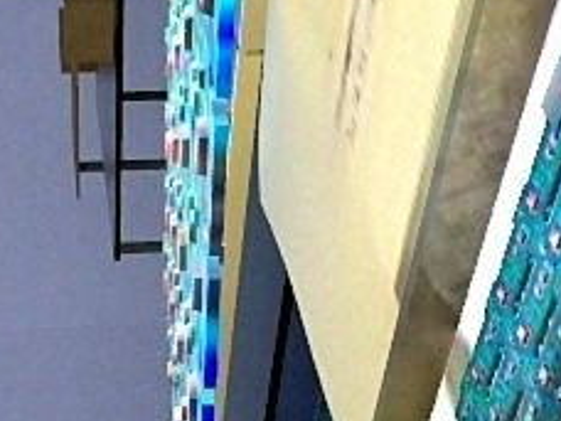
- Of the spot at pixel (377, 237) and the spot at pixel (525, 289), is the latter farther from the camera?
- No
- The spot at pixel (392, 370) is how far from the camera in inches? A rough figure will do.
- About 15 inches
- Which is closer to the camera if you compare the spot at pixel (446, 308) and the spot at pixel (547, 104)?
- The spot at pixel (547, 104)
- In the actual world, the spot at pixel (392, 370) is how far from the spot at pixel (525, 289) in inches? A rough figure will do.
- About 3 inches
